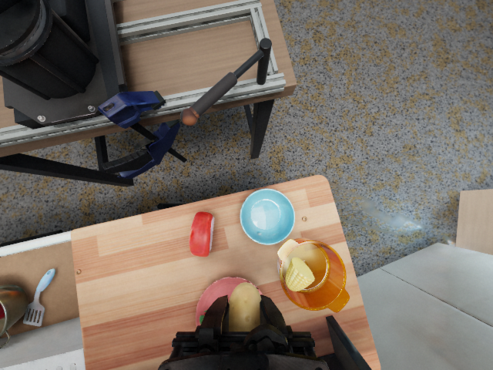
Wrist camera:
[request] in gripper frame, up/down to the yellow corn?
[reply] 1.9 cm up
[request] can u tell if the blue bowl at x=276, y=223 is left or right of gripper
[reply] right
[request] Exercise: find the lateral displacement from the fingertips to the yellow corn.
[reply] 6.6 cm to the right
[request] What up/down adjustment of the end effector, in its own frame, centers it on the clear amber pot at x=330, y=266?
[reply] 1.4 cm up
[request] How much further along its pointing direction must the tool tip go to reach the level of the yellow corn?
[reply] 4.9 cm
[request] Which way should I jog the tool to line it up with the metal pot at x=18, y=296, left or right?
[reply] left
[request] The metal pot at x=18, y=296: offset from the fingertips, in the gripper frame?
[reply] 40.2 cm to the left, 6.1 cm down, 14.7 cm forward
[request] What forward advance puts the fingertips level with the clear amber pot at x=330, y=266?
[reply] 7.4 cm
